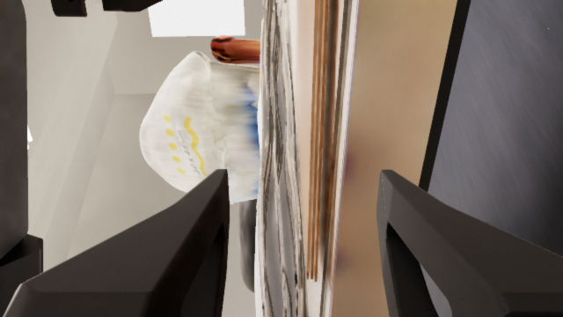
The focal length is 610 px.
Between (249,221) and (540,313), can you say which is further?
(249,221)

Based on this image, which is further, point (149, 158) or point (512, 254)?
point (149, 158)

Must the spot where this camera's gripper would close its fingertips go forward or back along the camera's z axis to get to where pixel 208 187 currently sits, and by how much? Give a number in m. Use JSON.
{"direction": "back", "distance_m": 0.024}

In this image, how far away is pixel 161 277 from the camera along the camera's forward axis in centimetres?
8.4

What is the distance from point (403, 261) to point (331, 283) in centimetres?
8.4

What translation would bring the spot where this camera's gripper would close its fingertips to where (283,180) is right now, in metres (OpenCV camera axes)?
(-0.004, 0.006, 0.255)

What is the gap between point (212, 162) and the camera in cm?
98.7

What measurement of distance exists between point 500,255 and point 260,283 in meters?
0.296

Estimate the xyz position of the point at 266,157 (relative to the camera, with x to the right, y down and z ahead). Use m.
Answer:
(-0.011, -0.001, 0.443)

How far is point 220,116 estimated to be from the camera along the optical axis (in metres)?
0.964

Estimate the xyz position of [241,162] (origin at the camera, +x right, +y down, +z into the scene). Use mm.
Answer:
(-65, 6, 1000)

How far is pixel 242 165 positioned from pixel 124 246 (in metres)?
0.909

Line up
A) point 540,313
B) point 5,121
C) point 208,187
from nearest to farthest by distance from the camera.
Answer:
point 540,313, point 208,187, point 5,121

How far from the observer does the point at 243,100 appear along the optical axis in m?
0.971

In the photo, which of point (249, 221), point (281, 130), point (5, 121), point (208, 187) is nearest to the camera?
point (208, 187)

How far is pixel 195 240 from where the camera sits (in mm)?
107

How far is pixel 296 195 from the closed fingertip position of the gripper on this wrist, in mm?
223

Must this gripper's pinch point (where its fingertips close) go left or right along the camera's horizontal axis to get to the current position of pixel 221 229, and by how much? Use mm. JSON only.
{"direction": "left", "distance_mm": 20}

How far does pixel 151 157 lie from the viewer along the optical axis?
1038 mm

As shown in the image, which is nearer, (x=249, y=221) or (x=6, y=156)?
(x=6, y=156)

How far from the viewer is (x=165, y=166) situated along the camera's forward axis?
1038 mm

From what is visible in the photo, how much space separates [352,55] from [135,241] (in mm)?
82

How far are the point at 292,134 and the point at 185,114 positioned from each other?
55.4cm

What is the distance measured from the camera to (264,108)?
1.666ft

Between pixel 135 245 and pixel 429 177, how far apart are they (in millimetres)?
248

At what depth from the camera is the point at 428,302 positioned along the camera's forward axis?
13.5 centimetres

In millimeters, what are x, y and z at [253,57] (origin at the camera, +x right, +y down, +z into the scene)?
(-47, -169, 1027)
